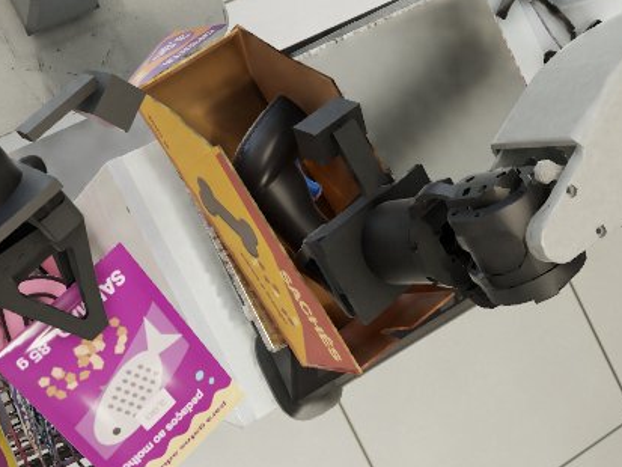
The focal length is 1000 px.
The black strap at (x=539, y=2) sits 110.7 cm from the camera.
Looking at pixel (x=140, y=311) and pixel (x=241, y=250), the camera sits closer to pixel (x=140, y=311).
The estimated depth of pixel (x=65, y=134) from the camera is 180.9 cm.
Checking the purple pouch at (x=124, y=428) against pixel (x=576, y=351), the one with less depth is the purple pouch at (x=124, y=428).
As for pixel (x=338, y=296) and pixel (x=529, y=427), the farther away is pixel (x=529, y=427).
